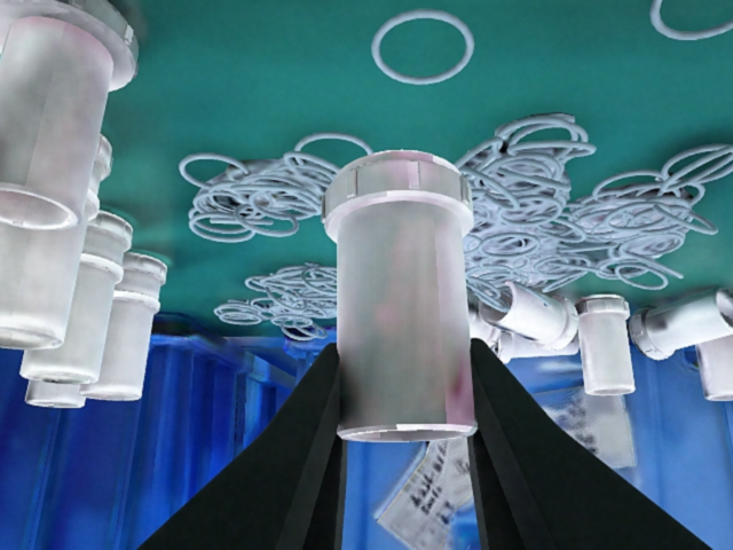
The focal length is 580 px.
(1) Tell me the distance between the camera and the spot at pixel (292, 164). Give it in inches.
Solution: 7.3
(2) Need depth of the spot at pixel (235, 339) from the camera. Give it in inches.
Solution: 17.1
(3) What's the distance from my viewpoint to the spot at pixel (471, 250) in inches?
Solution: 9.7
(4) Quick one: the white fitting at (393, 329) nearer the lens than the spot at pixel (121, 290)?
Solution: Yes
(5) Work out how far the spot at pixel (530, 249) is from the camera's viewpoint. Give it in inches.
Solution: 9.4
